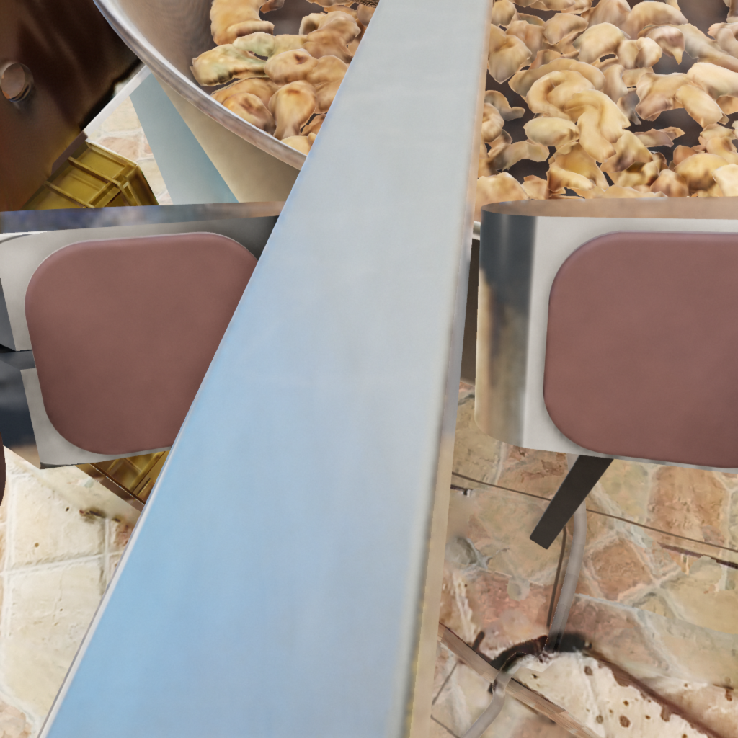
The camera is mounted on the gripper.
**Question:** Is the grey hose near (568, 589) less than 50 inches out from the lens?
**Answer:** yep

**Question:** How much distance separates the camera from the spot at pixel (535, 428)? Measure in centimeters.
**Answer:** 9.5 centimeters from the camera.

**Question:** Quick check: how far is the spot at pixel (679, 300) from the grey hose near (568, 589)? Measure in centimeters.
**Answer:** They're about 74.9 centimeters apart.

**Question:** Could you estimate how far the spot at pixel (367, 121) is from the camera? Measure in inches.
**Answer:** 3.6 inches.

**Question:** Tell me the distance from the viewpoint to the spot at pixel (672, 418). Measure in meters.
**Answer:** 0.086 meters from the camera.

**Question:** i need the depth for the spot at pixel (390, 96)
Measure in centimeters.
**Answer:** 9.7 centimeters from the camera.

